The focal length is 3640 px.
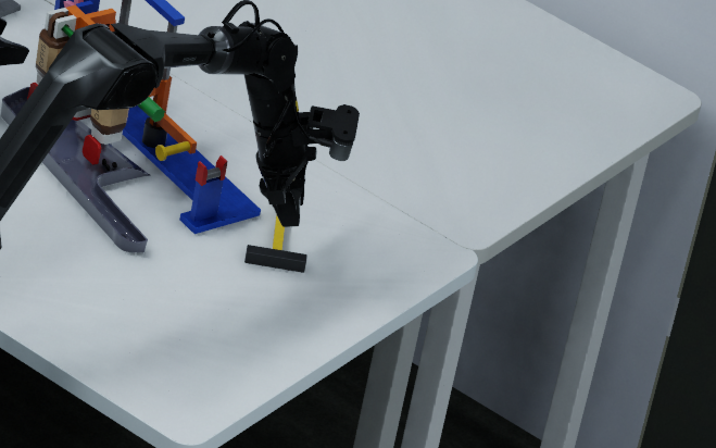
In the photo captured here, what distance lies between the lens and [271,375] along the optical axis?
171.26 inches

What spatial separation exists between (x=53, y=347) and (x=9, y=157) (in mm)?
298

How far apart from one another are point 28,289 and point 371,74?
733 millimetres

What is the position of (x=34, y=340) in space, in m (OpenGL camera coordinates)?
(-0.385, -0.139, -4.329)

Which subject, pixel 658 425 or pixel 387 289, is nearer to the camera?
pixel 387 289

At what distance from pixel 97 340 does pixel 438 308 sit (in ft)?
1.984

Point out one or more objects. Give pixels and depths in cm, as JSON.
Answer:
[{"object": "container", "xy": [109, 129], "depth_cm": 458.5}]

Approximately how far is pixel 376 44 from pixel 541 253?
0.534 metres

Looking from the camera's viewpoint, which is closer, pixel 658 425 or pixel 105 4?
pixel 105 4

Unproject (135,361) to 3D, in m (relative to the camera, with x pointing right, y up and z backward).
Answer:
(-0.265, -0.163, -4.328)

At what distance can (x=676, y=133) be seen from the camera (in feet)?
16.368

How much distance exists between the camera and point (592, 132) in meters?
4.917

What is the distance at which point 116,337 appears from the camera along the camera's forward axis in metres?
4.361

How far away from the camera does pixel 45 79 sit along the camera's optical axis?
13.554 ft

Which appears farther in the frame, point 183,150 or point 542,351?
point 542,351

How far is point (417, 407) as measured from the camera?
4.877 meters

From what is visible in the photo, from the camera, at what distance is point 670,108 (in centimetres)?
500.1

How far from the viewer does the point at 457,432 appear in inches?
218.90
